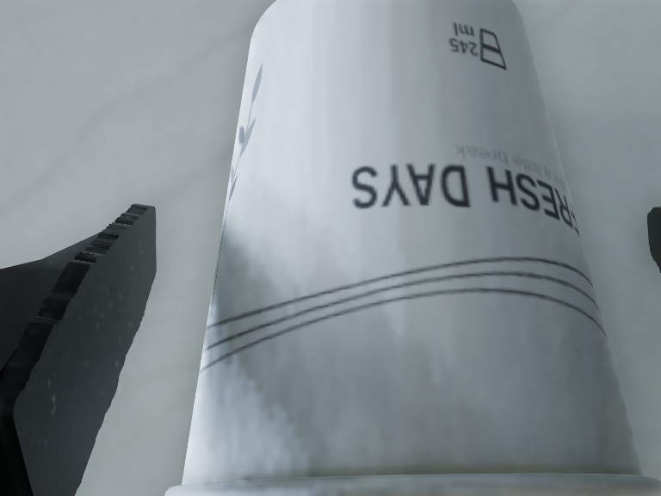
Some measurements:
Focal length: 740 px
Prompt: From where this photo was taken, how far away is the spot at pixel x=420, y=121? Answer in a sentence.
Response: The estimated depth of the spot at pixel x=420, y=121 from the camera is 10.6 cm.

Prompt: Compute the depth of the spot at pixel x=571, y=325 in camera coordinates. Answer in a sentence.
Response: The z-distance from the camera to the spot at pixel x=571, y=325 is 10.0 cm.

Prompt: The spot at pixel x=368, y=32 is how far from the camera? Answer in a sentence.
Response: The z-distance from the camera to the spot at pixel x=368, y=32 is 11.4 cm.

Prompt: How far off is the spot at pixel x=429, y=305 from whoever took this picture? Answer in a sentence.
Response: The picture puts the spot at pixel x=429, y=305 at a depth of 9.4 cm.

